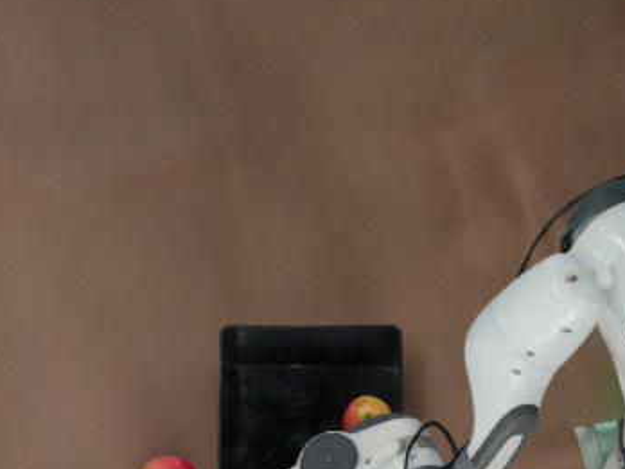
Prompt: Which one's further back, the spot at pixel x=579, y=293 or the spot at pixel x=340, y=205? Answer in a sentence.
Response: The spot at pixel x=340, y=205 is more distant.

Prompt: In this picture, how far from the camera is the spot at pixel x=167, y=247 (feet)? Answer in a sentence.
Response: I'd estimate 16.0 feet.

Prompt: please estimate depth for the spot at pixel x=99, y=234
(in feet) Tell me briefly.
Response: About 16.0 feet from the camera.

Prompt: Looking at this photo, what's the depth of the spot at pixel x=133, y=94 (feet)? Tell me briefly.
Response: About 16.4 feet from the camera.

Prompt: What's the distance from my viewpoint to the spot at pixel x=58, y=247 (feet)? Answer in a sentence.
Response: It's roughly 16.0 feet from the lens.

